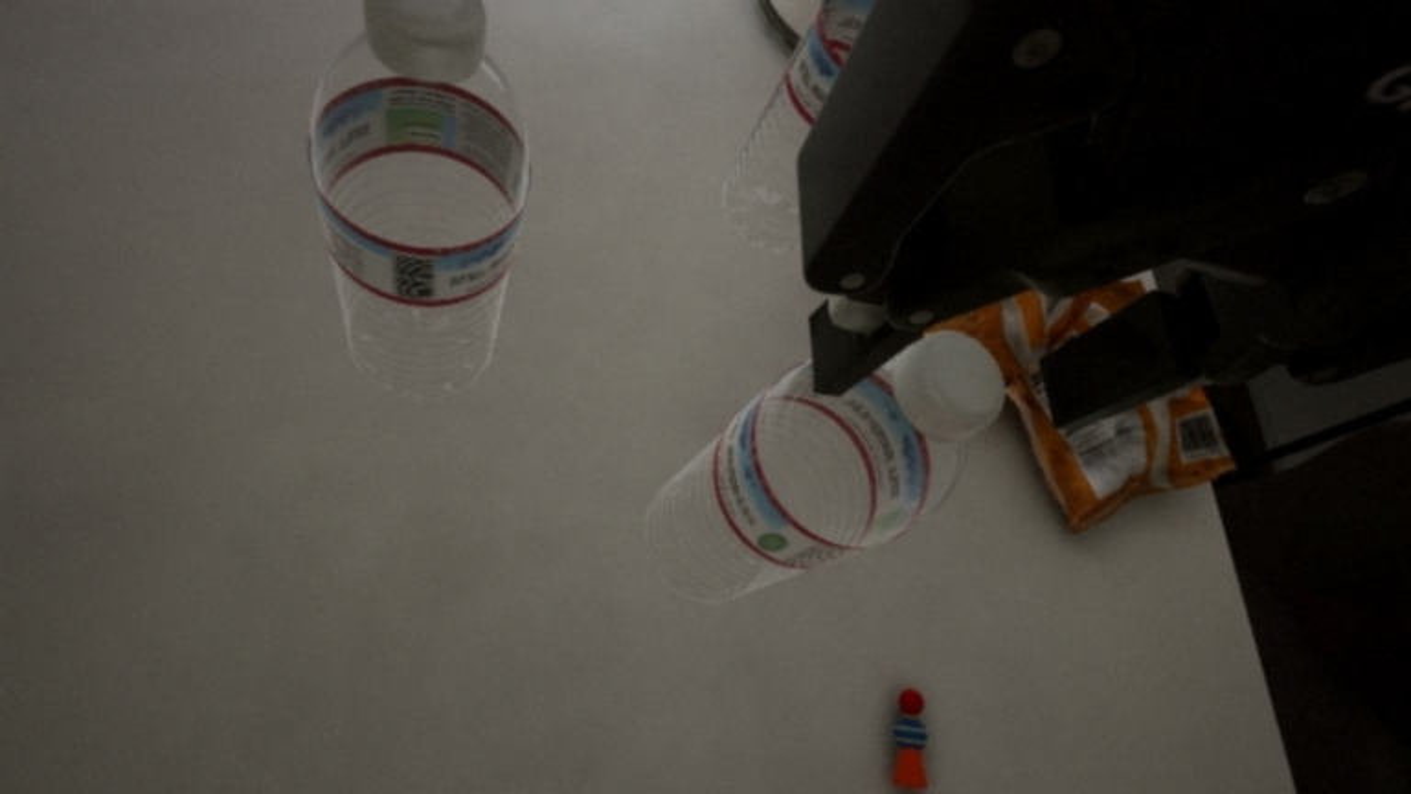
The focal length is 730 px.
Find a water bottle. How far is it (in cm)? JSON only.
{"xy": [728, 537], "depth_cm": 26.0}
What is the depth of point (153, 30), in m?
0.357
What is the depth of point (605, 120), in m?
0.432
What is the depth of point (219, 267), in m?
0.326
